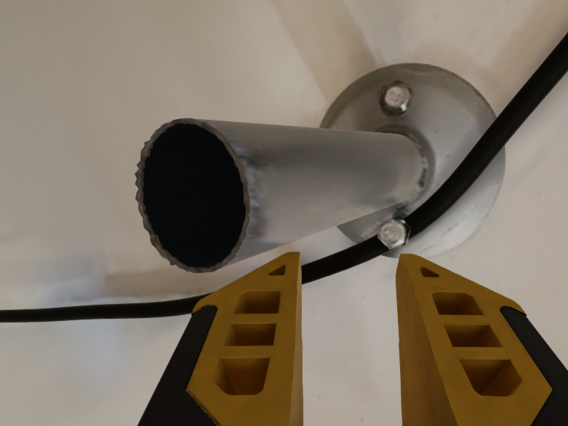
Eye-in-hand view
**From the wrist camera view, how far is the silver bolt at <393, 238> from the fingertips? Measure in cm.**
2.0 centimetres.

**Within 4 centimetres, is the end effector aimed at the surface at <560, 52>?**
No.

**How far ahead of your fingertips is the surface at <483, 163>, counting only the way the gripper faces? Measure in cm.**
2.7 centimetres.

